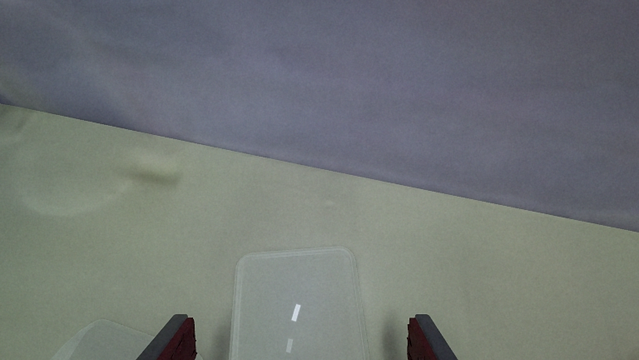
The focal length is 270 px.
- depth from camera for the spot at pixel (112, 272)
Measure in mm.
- 163 millimeters
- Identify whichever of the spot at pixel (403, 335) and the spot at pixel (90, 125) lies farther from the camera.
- The spot at pixel (90, 125)
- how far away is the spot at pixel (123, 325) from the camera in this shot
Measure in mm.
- 149 millimeters
